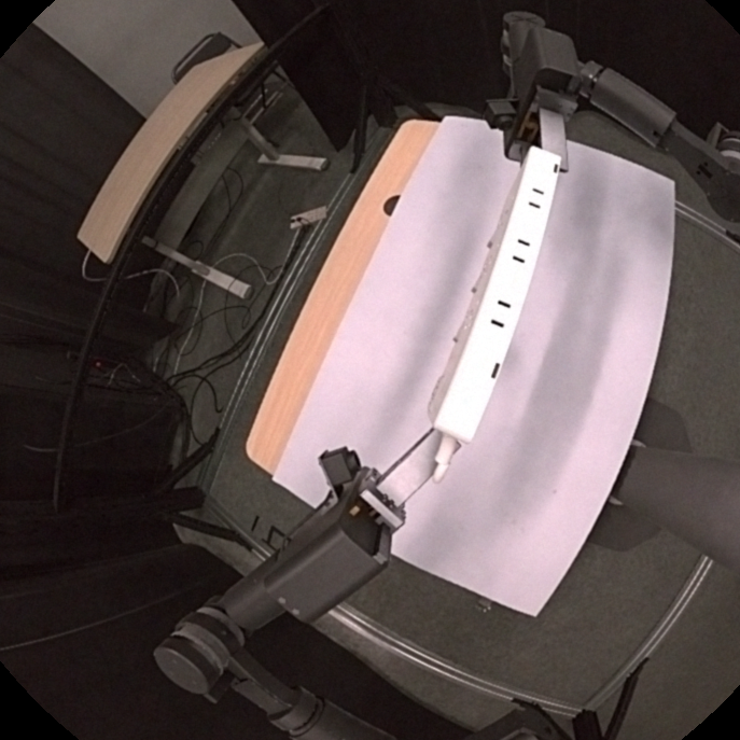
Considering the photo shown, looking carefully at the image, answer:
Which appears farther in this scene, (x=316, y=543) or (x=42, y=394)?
(x=42, y=394)

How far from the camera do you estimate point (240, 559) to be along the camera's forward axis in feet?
4.252

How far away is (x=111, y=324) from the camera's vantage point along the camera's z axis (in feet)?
4.414

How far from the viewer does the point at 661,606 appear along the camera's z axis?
67.2cm

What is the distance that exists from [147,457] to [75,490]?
396mm

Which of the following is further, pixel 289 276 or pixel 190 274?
pixel 190 274

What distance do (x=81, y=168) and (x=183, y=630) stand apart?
1.860 metres

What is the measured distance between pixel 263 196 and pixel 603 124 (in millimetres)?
1787

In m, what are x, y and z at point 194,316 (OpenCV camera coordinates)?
(-0.940, -0.281, 1.602)

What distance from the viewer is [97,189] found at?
111.4cm

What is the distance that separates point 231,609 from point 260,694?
93mm

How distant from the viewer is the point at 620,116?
0.789 feet

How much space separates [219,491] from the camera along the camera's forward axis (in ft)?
4.535

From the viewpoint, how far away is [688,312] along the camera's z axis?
0.811 metres

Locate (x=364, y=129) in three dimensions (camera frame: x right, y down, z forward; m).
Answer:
(-0.033, -1.093, 1.249)

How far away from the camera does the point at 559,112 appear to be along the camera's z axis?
19.3cm
